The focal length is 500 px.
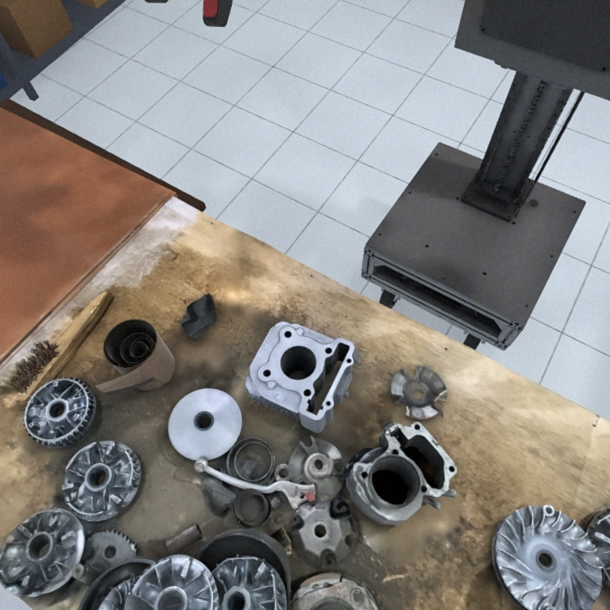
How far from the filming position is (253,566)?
24.79 inches

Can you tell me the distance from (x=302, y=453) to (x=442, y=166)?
125.7cm

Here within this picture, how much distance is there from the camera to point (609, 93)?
0.88 metres

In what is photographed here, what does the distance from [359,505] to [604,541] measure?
31.4 centimetres

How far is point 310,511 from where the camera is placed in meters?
0.68

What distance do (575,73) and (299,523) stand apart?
0.89 metres

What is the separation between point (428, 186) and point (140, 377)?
121.9 centimetres

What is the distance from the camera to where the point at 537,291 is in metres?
1.42

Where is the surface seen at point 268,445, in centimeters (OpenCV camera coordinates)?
(-5.4, 20.4, 72.1)

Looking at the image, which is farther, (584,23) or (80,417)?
(584,23)

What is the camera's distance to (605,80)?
86.7 centimetres

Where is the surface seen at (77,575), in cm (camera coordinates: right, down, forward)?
(-27.1, 32.2, 59.0)

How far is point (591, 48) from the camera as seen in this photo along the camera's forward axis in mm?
837

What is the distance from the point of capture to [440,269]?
146.9 centimetres

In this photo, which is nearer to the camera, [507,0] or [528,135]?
[507,0]

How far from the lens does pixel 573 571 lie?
1.958ft
